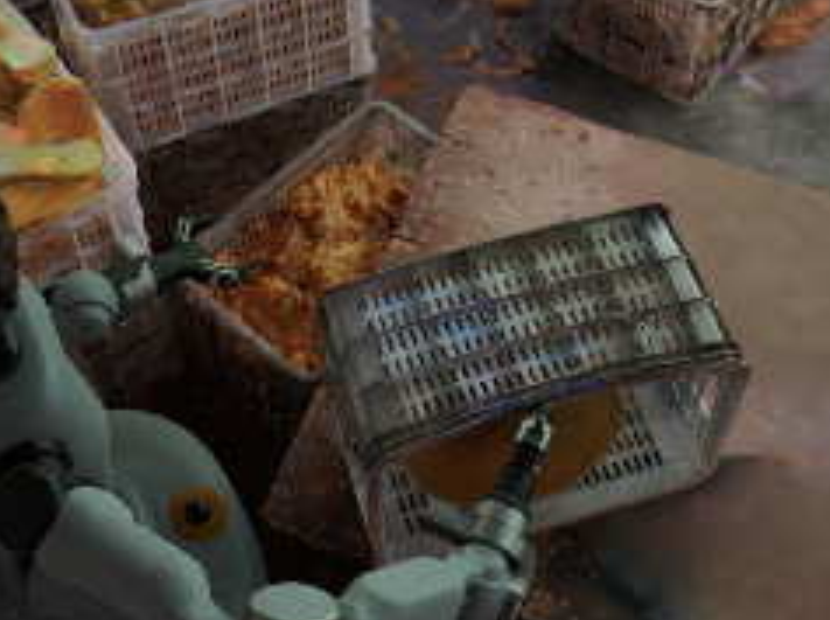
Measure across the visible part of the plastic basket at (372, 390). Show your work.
Actual size ≈ 53.3 cm
Edges: (340, 434), (724, 324)
Size in the image = √((724 − 340)² + (434 − 324)²) = 399 px
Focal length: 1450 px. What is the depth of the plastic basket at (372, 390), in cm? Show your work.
Distance from the camera = focal length × actual size ÷ size in the image = 1450 × 53.3 ÷ 399 = 193.7 cm
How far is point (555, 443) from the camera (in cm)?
201.3
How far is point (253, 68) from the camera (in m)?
2.522
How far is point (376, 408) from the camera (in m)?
1.878
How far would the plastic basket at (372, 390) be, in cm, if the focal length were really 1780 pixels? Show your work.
Distance from the camera = focal length × actual size ÷ size in the image = 1780 × 53.3 ÷ 399 = 237.8 cm
